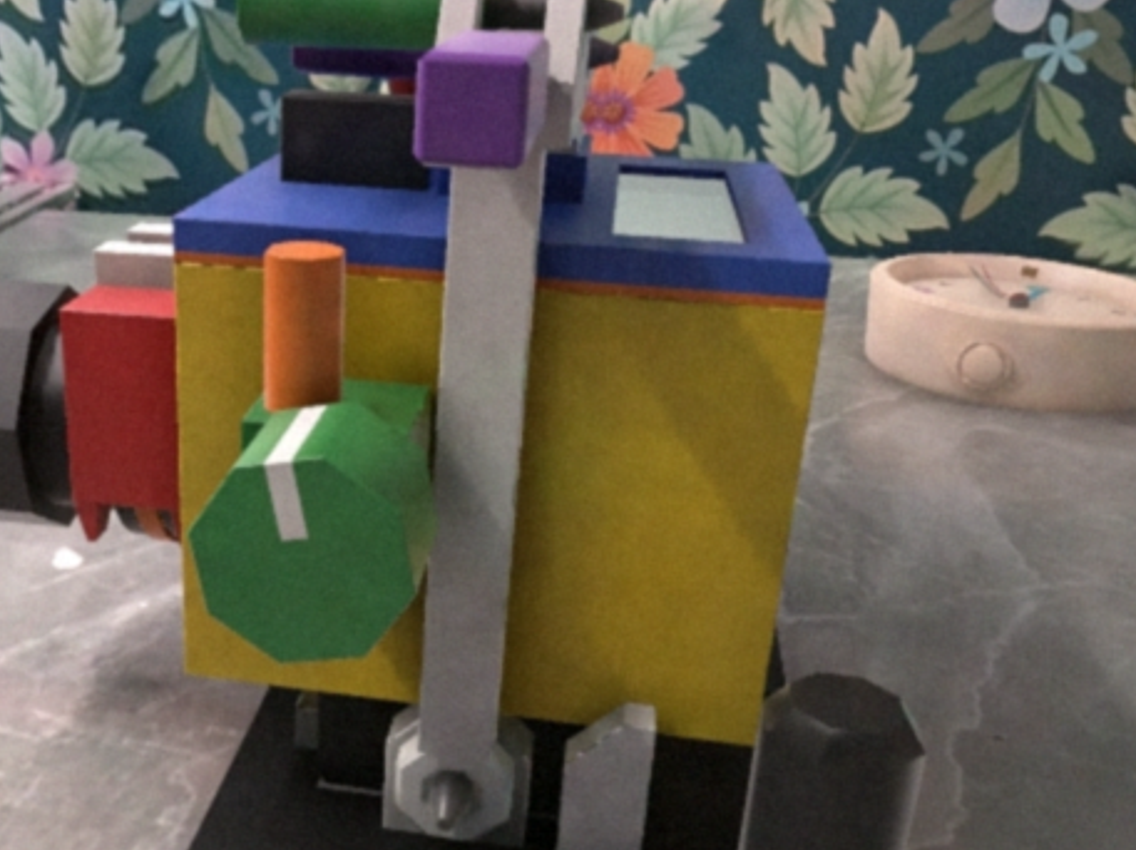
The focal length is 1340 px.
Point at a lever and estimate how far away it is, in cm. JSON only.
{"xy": [493, 120], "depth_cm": 16.4}
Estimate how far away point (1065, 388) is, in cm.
54.2
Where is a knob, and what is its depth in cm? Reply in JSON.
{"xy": [304, 575], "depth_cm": 19.5}
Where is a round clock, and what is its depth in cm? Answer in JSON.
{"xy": [1085, 344], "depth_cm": 53.2}
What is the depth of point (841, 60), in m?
0.839
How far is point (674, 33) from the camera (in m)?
0.846
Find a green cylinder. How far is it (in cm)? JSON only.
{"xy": [386, 13], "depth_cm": 21.7}
